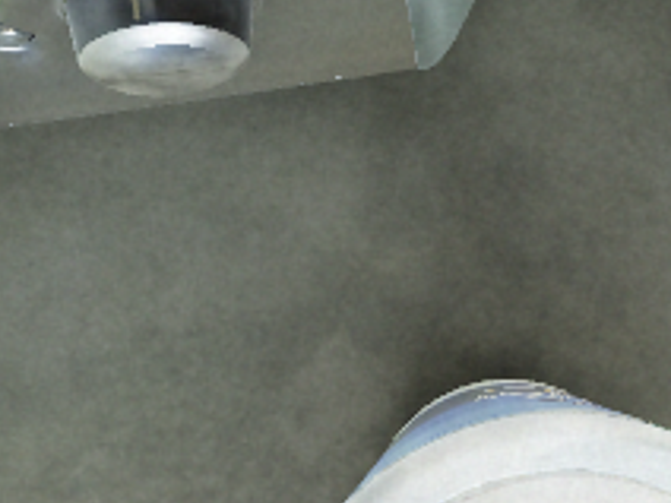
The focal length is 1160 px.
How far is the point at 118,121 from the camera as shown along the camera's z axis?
0.335 meters

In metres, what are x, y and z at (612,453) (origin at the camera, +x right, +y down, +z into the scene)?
(0.034, 0.025, 0.139)

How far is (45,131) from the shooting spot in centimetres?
33.7

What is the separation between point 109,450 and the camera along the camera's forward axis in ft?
1.076

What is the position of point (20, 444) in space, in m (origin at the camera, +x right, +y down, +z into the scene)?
(-0.088, 0.054, 0.331)

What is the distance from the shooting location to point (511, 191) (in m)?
0.322

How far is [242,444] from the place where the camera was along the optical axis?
32.4 cm

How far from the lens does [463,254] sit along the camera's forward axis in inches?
12.67

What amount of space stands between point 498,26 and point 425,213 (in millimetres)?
57

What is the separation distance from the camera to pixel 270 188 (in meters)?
0.329

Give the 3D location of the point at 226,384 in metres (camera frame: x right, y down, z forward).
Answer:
(-0.030, 0.037, 0.326)

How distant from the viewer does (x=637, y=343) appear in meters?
0.315

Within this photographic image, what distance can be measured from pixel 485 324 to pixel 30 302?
12.9 cm

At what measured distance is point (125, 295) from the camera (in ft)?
1.086

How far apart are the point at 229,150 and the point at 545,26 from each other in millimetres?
96
